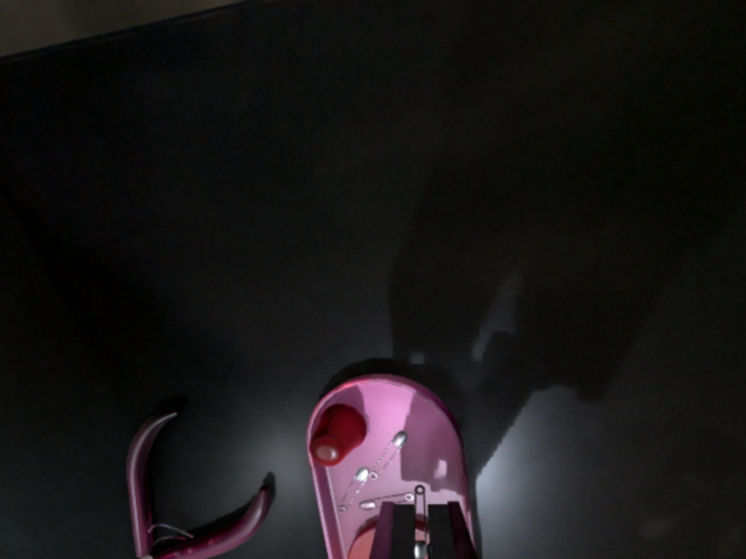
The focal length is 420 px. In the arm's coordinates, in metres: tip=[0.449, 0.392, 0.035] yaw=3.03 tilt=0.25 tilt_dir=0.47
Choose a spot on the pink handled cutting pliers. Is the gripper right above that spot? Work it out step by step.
Pink handled cutting pliers: at (141, 440)
Spot straight below the gripper: (430, 492)
Error right in the image ≈ -0.131 m
Error up in the image ≈ 0.012 m
Image right, in the arm's axes = (cos(yaw), sin(yaw)) = (cos(3.03), sin(3.03)) = (-0.994, 0.111)
Image up, in the arm's axes = (-sin(yaw), cos(yaw)) = (-0.111, -0.994)
Move = error right · image right + error up · image up = -0.131 · (-0.994, 0.111) + 0.012 · (-0.111, -0.994) = (0.129, -0.026) m
Target = tip + move = (0.449, 0.392) + (0.129, -0.026) = (0.578, 0.366) m
Length of the move = √(0.129² + (-0.026)²) = 0.132 m
Lined up (within 0.02 m)? 0.132 ≥ 0.02, so no
